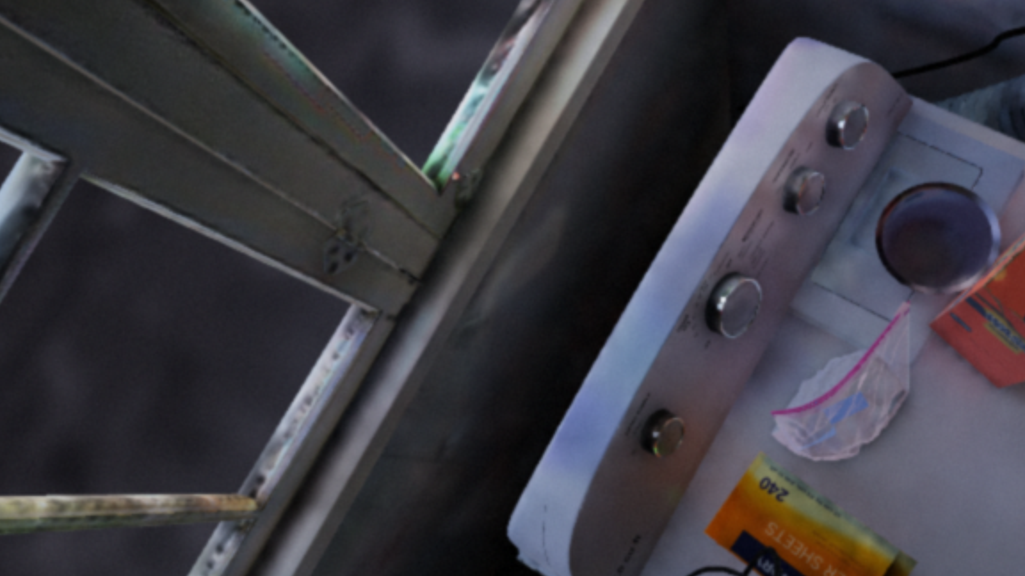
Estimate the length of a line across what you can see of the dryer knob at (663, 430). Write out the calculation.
Real size ≈ 4.9 cm
Opposite edges: (651, 455), (672, 413)
Size in the image = sqrt((672 - 651)^2 + (455 - 413)^2) = 47 px
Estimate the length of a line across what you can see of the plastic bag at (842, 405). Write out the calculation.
Real size ≈ 17.1 cm
Opposite edges: (791, 449), (909, 350)
Size in the image = sqrt((909 - 791)^2 + (449 - 350)^2) = 154 px
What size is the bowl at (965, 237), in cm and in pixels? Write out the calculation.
Real size ≈ 12.7 cm
Opposite edges: (937, 181), (937, 294)
Size in the image = 294 - 181 = 113 px
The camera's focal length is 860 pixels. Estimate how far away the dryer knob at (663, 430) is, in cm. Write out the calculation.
Distance = focal length * real size / size in the image = 860 * 4.9 / 47 = 89.7 cm
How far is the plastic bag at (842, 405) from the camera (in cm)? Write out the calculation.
Distance = focal length * real size / size in the image = 860 * 17.1 / 154 = 95.5 cm
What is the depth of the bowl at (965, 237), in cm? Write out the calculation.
Distance = focal length * real size / size in the image = 860 * 12.7 / 113 = 96.7 cm
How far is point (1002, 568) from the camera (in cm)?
92.7
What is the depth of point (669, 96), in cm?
134.9
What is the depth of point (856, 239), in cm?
102.9
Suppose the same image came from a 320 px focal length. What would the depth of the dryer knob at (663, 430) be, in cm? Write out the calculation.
Distance = focal length * real size / size in the image = 320 * 4.9 / 47 = 33.4 cm
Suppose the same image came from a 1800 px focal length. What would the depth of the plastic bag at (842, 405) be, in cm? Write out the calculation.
Distance = focal length * real size / size in the image = 1800 * 17.1 / 154 = 199.9 cm
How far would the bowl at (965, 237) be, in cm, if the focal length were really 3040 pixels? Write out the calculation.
Distance = focal length * real size / size in the image = 3040 * 12.7 / 113 = 341.7 cm
